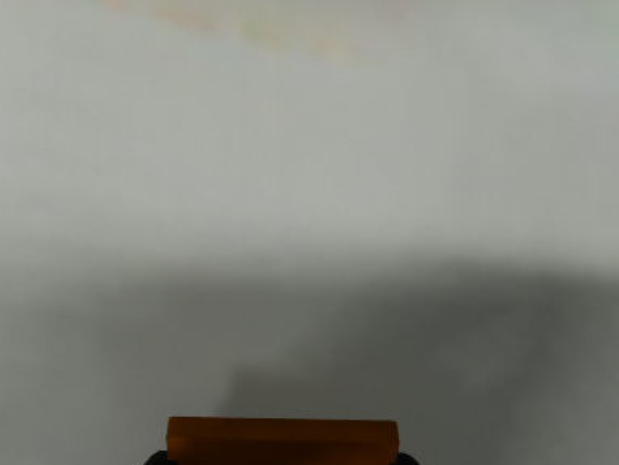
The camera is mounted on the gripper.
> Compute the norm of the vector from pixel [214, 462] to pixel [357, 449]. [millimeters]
16 millimeters.
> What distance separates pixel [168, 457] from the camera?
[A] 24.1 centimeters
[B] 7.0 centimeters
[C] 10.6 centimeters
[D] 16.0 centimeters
C
